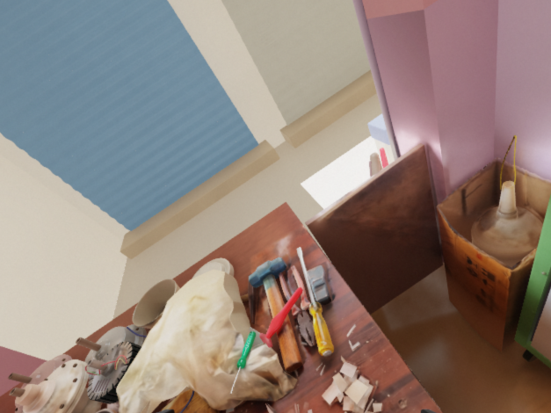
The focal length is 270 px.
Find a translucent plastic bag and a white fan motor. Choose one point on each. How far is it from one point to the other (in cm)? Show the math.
Translucent plastic bag: at (163, 366), depth ~ 50.1 cm
White fan motor: at (69, 399), depth ~ 57.9 cm
Offset across the image ~ 26.8 cm
Depth offset = 57.9 - 50.1 = 7.8 cm
Total distance = sqrt(offset across the image**2 + depth offset**2) = sqrt(26.8**2 + 7.8**2) = 27.9 cm
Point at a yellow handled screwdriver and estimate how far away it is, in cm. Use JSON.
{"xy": [322, 332], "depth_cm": 50.1}
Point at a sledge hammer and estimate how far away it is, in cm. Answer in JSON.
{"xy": [268, 278], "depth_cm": 65.2}
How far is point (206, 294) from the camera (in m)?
0.57
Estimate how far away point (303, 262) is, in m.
0.67
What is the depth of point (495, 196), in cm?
101.1
